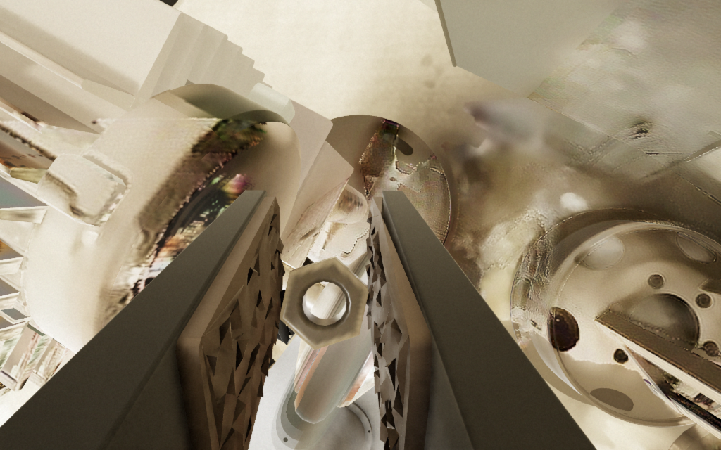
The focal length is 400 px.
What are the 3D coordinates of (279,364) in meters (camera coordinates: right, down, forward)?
(-0.219, 0.379, 1.083)

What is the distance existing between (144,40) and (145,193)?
5.8cm

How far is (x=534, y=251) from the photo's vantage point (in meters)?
1.25

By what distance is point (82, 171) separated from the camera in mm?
124

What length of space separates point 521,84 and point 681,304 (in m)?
0.73

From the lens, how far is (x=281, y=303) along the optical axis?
3.13 inches

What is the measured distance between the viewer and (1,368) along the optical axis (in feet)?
0.50

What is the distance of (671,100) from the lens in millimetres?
890

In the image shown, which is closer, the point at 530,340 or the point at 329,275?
the point at 329,275

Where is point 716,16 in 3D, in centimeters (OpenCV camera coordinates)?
(54.2, -31.8, 60.7)

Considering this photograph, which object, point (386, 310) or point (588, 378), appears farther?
point (588, 378)

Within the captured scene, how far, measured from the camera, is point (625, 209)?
1.22 metres

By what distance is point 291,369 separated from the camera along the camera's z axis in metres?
1.08

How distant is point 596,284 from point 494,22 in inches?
27.57

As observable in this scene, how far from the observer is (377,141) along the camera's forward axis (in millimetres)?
1060

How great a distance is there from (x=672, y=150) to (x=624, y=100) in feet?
0.94

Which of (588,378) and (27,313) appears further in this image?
(588,378)
